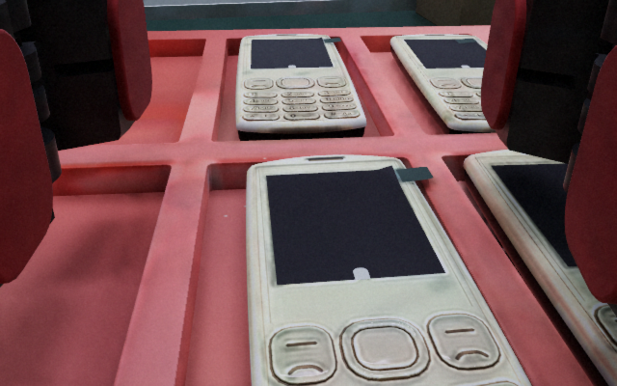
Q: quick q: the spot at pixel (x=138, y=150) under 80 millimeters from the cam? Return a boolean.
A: False
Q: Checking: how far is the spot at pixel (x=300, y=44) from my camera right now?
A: 302 millimeters.
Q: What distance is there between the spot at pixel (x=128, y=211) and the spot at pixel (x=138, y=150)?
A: 26 millimeters.
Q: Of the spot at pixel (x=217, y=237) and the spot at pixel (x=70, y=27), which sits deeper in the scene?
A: The spot at pixel (x=217, y=237).
